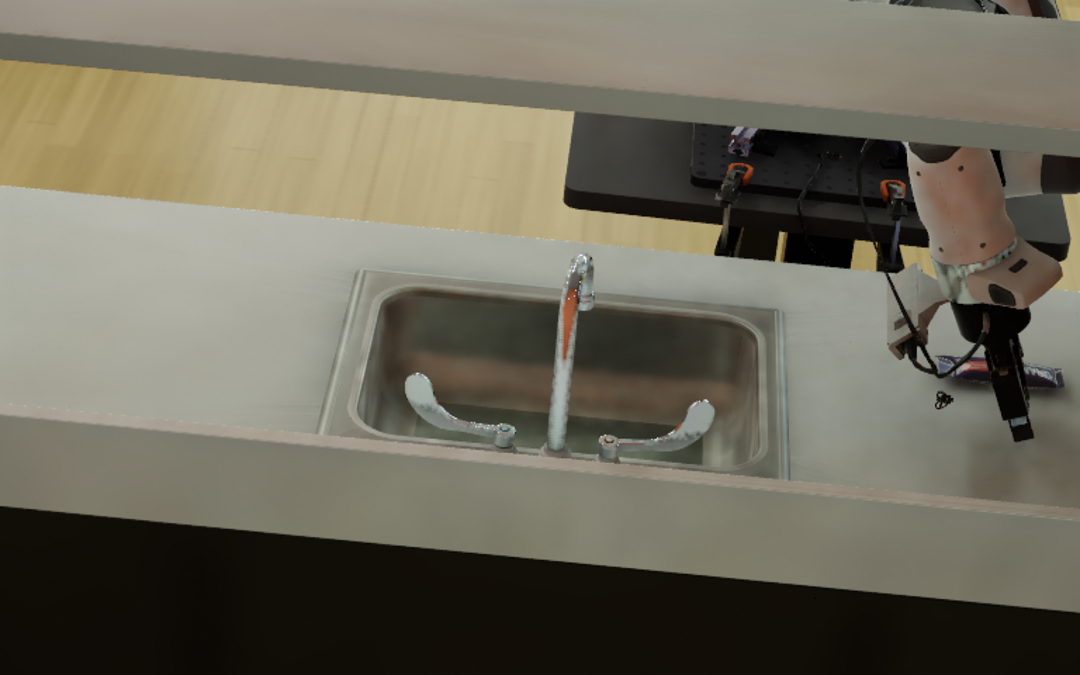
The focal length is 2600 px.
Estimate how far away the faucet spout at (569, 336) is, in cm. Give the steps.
Real span ≈ 19.5 cm
Opposite edges: (548, 445), (586, 253)
Span in the image = √((586 − 548)² + (445 − 253)²) = 196 px
Depth = focal length × real span / span in the image = 2600 × 19.5 / 196 = 258.7 cm
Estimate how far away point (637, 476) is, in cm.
242.2
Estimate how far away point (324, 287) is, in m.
2.88
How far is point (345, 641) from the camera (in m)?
2.54
